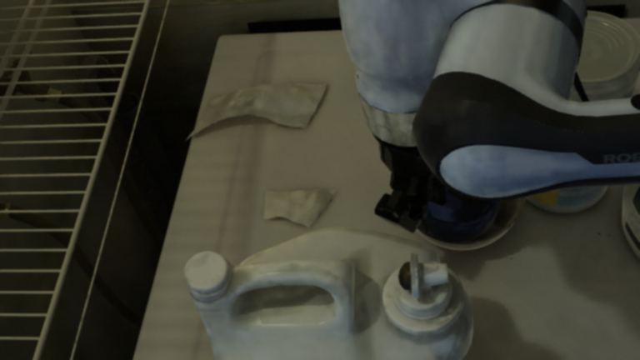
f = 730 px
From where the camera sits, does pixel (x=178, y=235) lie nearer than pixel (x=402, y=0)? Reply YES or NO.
NO
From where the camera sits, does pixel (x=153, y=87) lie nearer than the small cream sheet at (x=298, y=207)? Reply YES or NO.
NO
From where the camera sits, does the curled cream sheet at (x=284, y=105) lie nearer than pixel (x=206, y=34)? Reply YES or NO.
YES
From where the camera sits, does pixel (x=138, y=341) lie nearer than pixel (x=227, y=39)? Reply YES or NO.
YES
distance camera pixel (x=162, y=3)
About 122.9 centimeters
